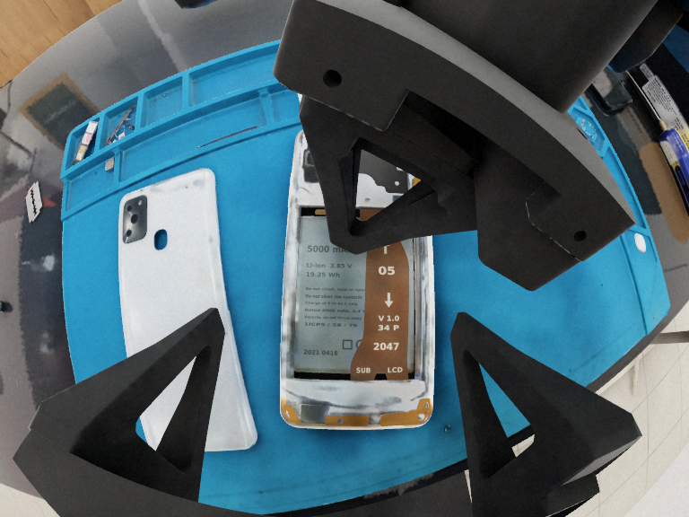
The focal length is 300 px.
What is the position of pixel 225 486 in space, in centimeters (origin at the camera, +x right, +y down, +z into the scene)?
(-6.6, 12.8, 12.6)

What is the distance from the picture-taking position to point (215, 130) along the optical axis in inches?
6.86

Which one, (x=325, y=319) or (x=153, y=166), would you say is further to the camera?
(x=153, y=166)

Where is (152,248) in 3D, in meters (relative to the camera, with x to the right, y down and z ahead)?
(-0.111, -0.006, 0.151)

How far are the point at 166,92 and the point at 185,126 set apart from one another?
0.05m

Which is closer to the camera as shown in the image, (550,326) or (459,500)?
(550,326)

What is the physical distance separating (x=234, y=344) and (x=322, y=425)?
6.0 centimetres

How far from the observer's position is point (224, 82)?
0.18 m

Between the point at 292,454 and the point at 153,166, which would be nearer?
the point at 292,454

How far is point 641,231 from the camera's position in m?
0.16

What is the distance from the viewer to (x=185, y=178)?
16.1 cm

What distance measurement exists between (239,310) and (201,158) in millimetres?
99

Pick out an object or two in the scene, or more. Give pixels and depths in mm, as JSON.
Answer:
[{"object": "razor blade", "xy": [38, 200], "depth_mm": 165}]

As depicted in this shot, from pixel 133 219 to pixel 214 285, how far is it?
7.4 centimetres

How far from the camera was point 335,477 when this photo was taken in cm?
13.0

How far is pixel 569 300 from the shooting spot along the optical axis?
153 millimetres

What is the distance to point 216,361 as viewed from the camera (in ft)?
0.34

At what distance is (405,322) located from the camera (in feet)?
0.46
